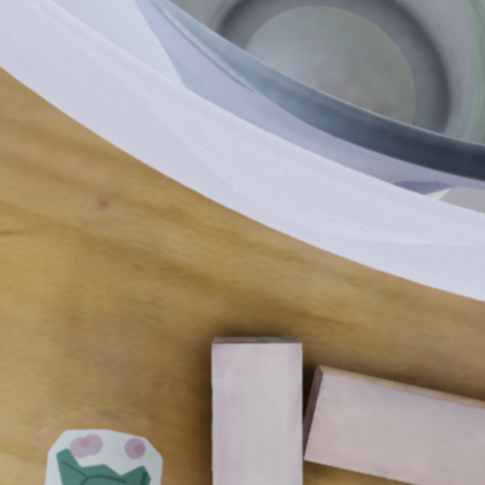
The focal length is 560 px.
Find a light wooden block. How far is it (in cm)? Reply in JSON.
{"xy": [245, 450], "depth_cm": 15.1}
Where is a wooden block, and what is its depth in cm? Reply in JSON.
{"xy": [340, 430], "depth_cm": 15.1}
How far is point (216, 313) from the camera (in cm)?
16.5
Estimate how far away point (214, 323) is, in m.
0.17
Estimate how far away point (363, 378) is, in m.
0.15
